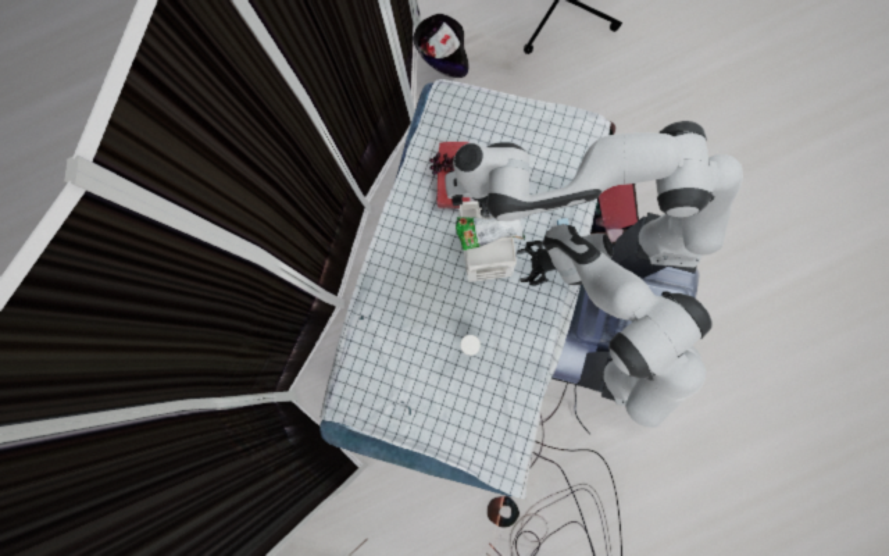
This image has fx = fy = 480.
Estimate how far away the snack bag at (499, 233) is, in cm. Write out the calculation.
True span ≈ 20.1 cm
Edges: (457, 233), (523, 233)
Span in the image = 523 − 457 = 66 px
Distance from the camera = focal length × true span ÷ span in the image = 480 × 20.1 ÷ 66 = 146.2 cm
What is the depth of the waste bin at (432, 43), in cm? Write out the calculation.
True span ≈ 30.8 cm
Edges: (434, 13), (444, 76)
Span in the image = √((444 − 434)² + (76 − 13)²) = 64 px
Distance from the camera = focal length × true span ÷ span in the image = 480 × 30.8 ÷ 64 = 231.0 cm
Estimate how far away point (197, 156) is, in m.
1.01
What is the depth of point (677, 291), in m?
1.62
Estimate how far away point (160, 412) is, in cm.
125.5
